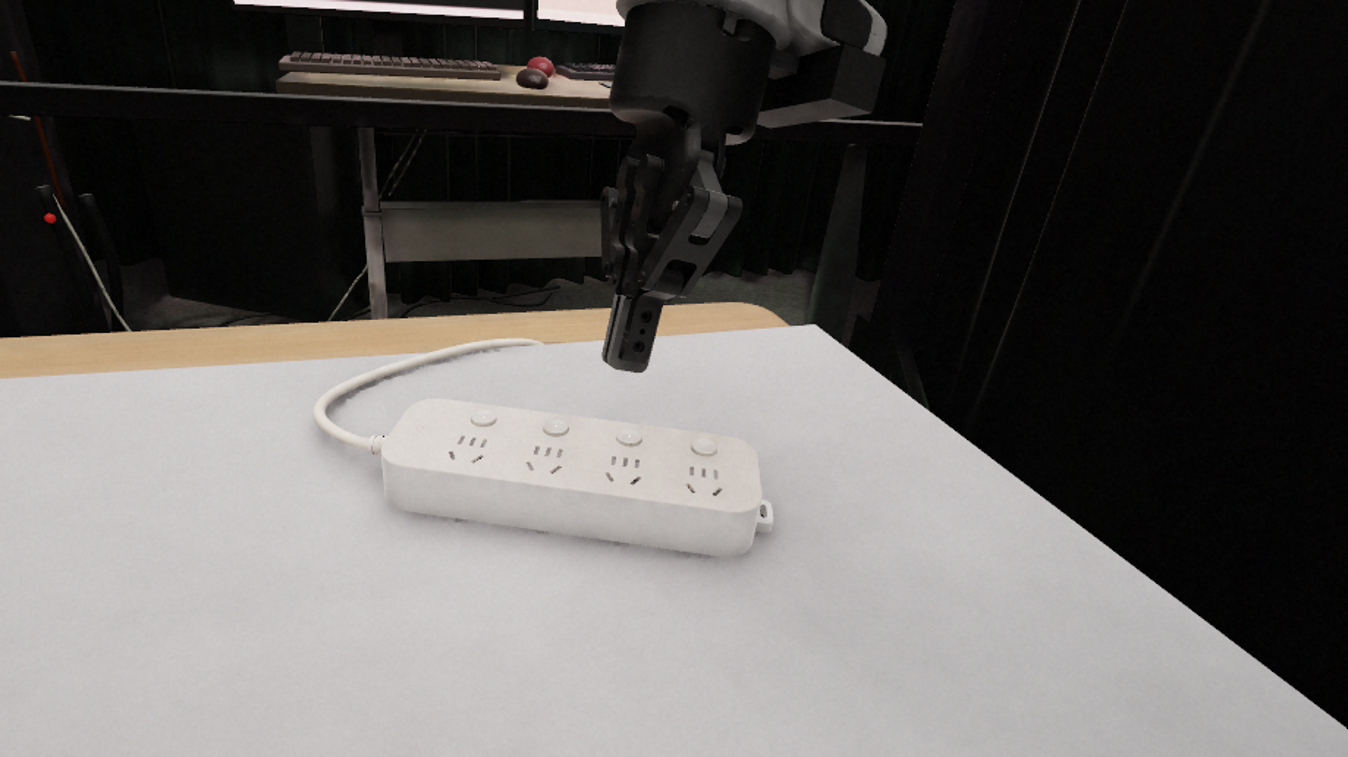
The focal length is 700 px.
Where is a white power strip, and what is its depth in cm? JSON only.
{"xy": [566, 489], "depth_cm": 35.4}
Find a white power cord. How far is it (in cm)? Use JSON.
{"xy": [335, 430], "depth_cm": 40.9}
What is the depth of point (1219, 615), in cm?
120.6
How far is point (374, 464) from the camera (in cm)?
41.2
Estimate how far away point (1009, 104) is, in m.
1.62
